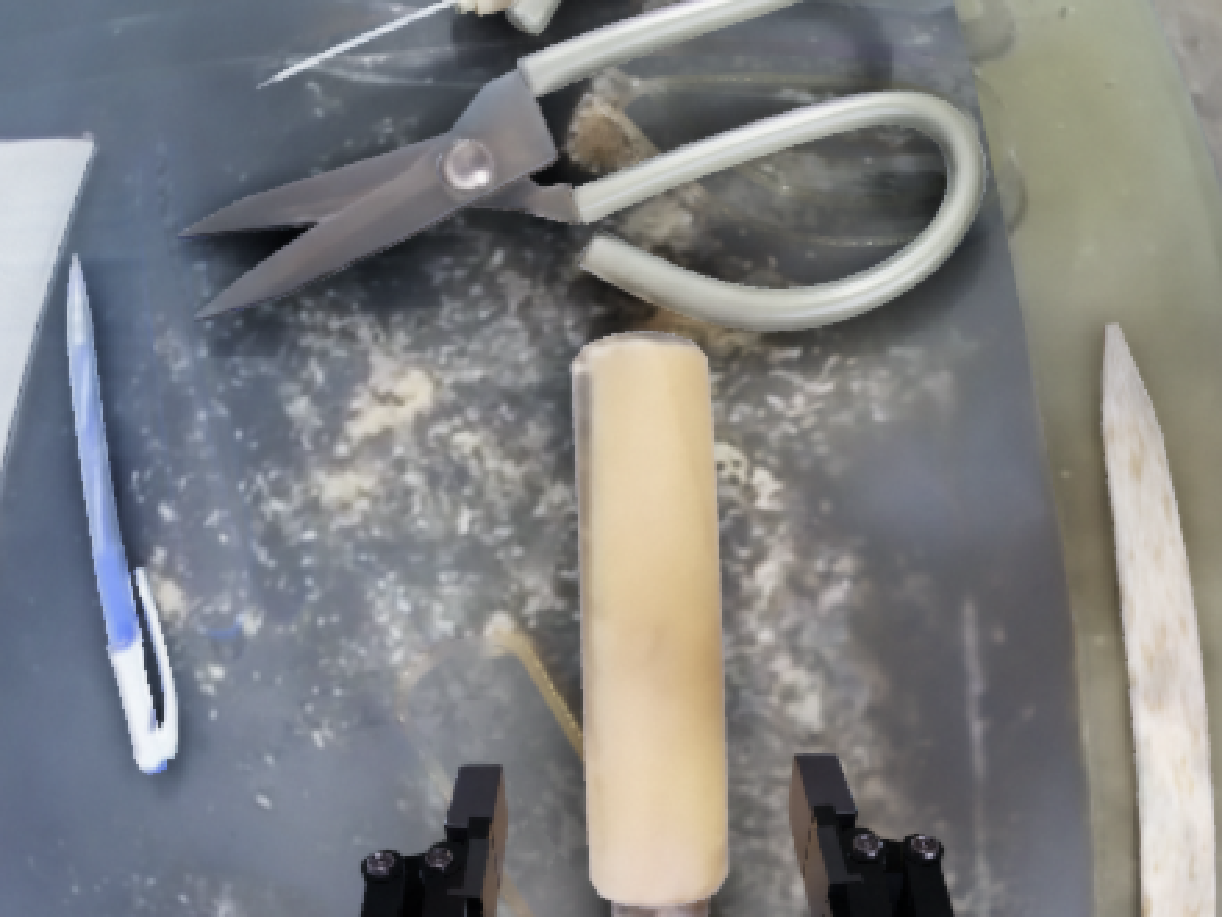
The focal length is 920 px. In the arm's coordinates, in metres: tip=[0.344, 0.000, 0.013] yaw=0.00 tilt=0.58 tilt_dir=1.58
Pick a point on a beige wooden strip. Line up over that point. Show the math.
Beige wooden strip: at (1173, 659)
Going straight down, the gripper lands at: (648, 786)
Gap right in the picture ≈ 0.129 m
Gap up in the picture ≈ 0.016 m
Picture right, in the arm's axes = (cos(yaw), sin(yaw)) = (cos(0.00), sin(0.00)) = (1.000, 0.000)
Picture up, in the arm's axes = (-sin(yaw), cos(yaw)) = (0.000, 1.000)
Move = gap right × picture right + gap up × picture up = 0.129 × (1.000, 0.000) + 0.016 × (0.000, 1.000) = (0.129, 0.016) m
Target = tip + move = (0.344, 0.000) + (0.129, 0.016) = (0.473, 0.016) m
Length of the move = √(0.129² + 0.016²) = 0.130 m
Already lined up (within 0.02 m)? 0.130 ≥ 0.02, so no
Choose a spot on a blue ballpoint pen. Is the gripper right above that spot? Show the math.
Blue ballpoint pen: at (112, 546)
Going straight down, the gripper lands at: (648, 786)
Gap right in the picture ≈ -0.135 m
Gap up in the picture ≈ 0.051 m
Picture right, in the arm's axes = (cos(yaw), sin(yaw)) = (cos(0.00), sin(0.00)) = (1.000, 0.000)
Picture up, in the arm's axes = (-sin(yaw), cos(yaw)) = (0.000, 1.000)
Move = gap right × picture right + gap up × picture up = -0.135 × (1.000, 0.000) + 0.051 × (0.000, 1.000) = (-0.135, 0.051) m
Target = tip + move = (0.344, 0.000) + (-0.135, 0.051) = (0.209, 0.051) m
Length of the move = √((-0.135)² + 0.051²) = 0.144 m
Lined up (within 0.02 m)? 0.144 ≥ 0.02, so no
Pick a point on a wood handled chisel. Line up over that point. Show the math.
Wood handled chisel: at (656, 621)
Going straight down, the gripper lands at: (648, 786)
Gap right in the picture ≈ 0.003 m
Gap up in the picture ≈ 0.034 m
Picture right, in the arm's axes = (cos(yaw), sin(yaw)) = (cos(0.00), sin(0.00)) = (1.000, 0.000)
Picture up, in the arm's axes = (-sin(yaw), cos(yaw)) = (0.000, 1.000)
Move = gap right × picture right + gap up × picture up = 0.003 × (1.000, 0.000) + 0.034 × (0.000, 1.000) = (0.003, 0.034) m
Target = tip + move = (0.344, 0.000) + (0.003, 0.034) = (0.347, 0.034) m
Length of the move = √(0.003² + 0.034²) = 0.034 m
Already lined up (within 0.02 m)? 0.034 ≥ 0.02, so no
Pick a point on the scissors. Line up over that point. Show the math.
Scissors: at (465, 176)
Going straight down, the gripper lands at: (648, 786)
Gap right in the picture ≈ -0.040 m
Gap up in the picture ≈ 0.141 m
Picture right, in the arm's axes = (cos(yaw), sin(yaw)) = (cos(0.00), sin(0.00)) = (1.000, 0.000)
Picture up, in the arm's axes = (-sin(yaw), cos(yaw)) = (0.000, 1.000)
Move = gap right × picture right + gap up × picture up = -0.040 × (1.000, 0.000) + 0.141 × (0.000, 1.000) = (-0.040, 0.141) m
Target = tip + move = (0.344, 0.000) + (-0.040, 0.141) = (0.304, 0.141) m
Length of the move = √((-0.040)² + 0.141²) = 0.147 m
Already lined up (within 0.02 m)? 0.147 ≥ 0.02, so no
